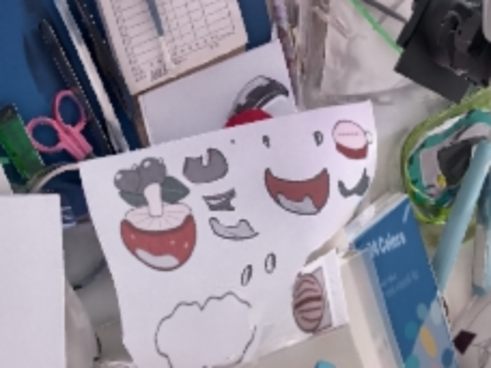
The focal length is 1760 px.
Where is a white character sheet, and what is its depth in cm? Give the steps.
Position in the image: (166, 246)
Edges: (223, 129), (270, 333)
Span in pixels = √((270 - 223)² + (333 - 129)²) = 209 px
True span ≈ 17.4 cm
Depth = focal length × true span / span in pixels = 1760 × 17.4 / 209 = 146.5 cm
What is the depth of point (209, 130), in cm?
151.0
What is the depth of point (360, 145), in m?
1.55
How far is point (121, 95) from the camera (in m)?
1.46
